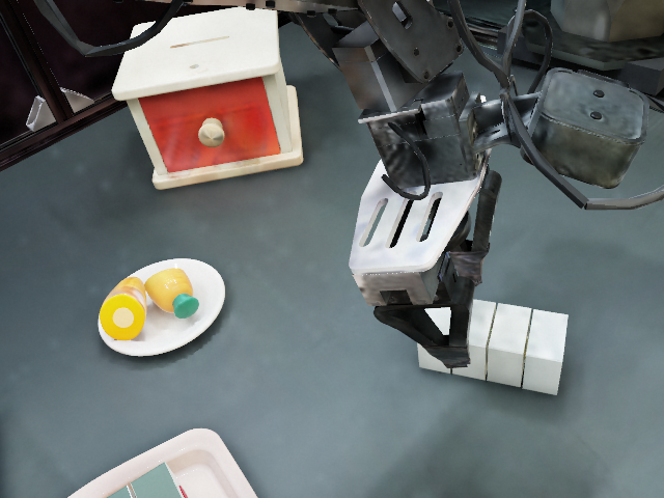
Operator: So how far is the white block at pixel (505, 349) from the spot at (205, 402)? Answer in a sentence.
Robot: The 3D distance between the white block at pixel (505, 349) and the spot at (205, 402) comes to 20.6 cm.
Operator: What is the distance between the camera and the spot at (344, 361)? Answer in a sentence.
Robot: The photo places the spot at (344, 361) at a depth of 43.8 cm.
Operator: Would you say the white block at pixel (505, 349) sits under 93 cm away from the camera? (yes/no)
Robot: yes
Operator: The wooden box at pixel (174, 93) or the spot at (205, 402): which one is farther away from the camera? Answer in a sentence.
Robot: Comparing the wooden box at pixel (174, 93) with the spot at (205, 402), the object at greater depth is the wooden box at pixel (174, 93).
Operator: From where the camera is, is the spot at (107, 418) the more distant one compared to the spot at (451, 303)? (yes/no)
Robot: yes
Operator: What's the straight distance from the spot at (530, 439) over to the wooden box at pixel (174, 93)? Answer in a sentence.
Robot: A string stretched from the spot at (530, 439) to the wooden box at pixel (174, 93) would measure 41.7 cm.
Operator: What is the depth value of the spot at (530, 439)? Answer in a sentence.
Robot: Seen from the camera, the spot at (530, 439) lies at a depth of 37.3 cm.
